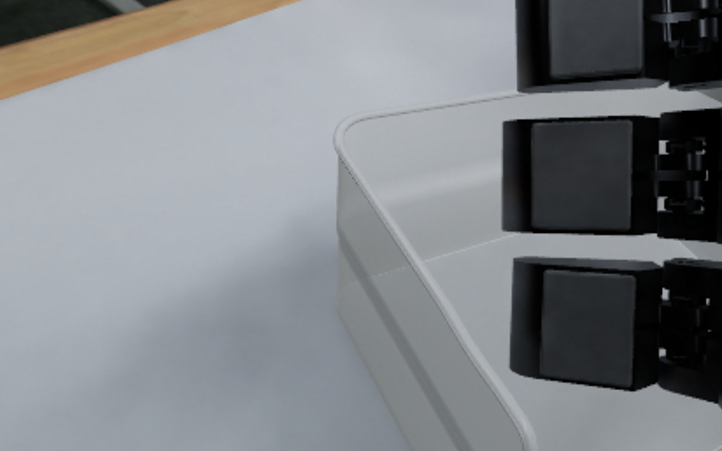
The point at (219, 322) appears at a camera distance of 24.2 centimetres.
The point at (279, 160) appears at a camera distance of 31.6 centimetres.
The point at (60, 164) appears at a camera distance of 28.7 centimetres.
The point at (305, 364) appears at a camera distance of 23.5 centimetres.
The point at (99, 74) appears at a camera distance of 34.0 centimetres.
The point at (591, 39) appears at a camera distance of 12.8 centimetres.
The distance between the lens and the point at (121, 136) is 30.8 centimetres.
